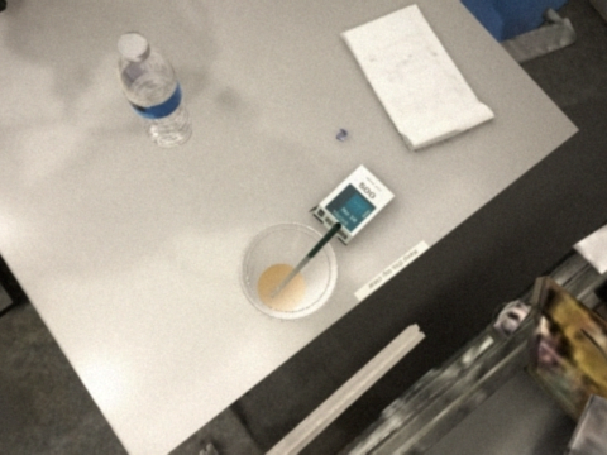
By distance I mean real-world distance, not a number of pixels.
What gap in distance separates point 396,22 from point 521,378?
537 millimetres

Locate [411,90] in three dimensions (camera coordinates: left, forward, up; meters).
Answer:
(-0.159, 0.689, 0.203)

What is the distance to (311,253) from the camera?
452mm

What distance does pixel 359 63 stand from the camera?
69.1 centimetres

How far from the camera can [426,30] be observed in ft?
2.35

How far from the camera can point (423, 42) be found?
71.1cm

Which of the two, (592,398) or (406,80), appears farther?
(406,80)

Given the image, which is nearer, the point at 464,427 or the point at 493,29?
the point at 464,427

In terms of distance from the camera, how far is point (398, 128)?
2.200ft

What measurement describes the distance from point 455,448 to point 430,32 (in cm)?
58.7

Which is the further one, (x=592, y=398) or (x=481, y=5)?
(x=481, y=5)

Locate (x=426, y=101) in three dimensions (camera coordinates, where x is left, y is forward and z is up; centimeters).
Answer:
(-18.0, 68.7, 18.5)

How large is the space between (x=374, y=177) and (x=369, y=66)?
181mm

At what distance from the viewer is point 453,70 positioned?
70.3 cm

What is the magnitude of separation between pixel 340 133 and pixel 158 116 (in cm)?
25.6

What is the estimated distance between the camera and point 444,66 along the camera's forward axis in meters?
0.70

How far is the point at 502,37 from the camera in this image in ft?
2.92
